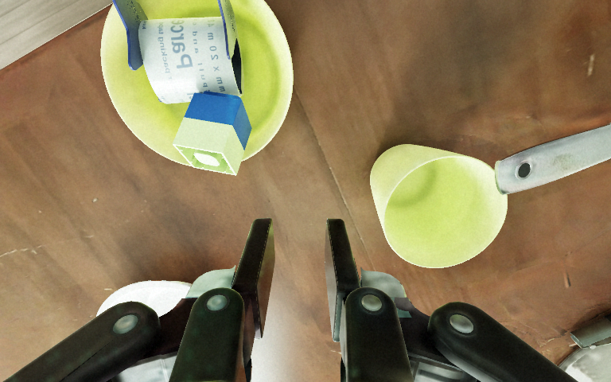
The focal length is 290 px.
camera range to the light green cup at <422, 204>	25.5 centimeters.
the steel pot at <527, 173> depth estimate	15.8 centimeters.
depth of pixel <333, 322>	8.3 centimeters.
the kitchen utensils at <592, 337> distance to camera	30.2 centimeters.
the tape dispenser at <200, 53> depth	17.6 centimeters.
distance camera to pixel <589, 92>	23.6 centimeters.
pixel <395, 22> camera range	21.8 centimeters.
